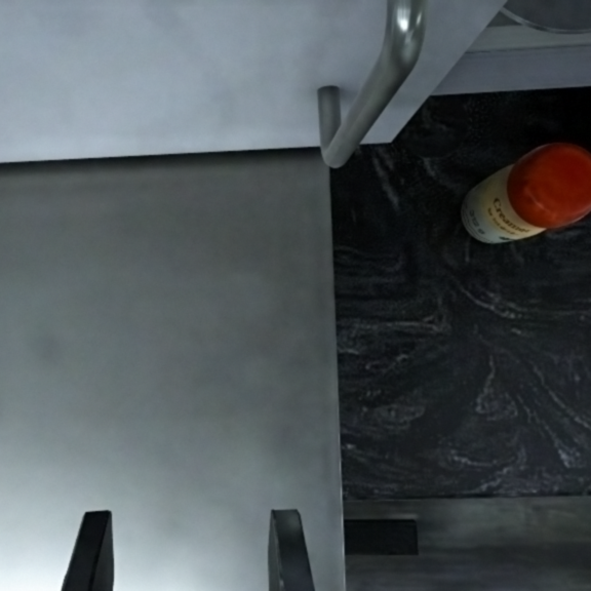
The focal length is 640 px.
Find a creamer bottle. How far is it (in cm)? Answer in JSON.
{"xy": [494, 223], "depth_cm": 65.6}
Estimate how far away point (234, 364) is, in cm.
30.5
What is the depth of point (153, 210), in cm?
31.1
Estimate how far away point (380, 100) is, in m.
0.147
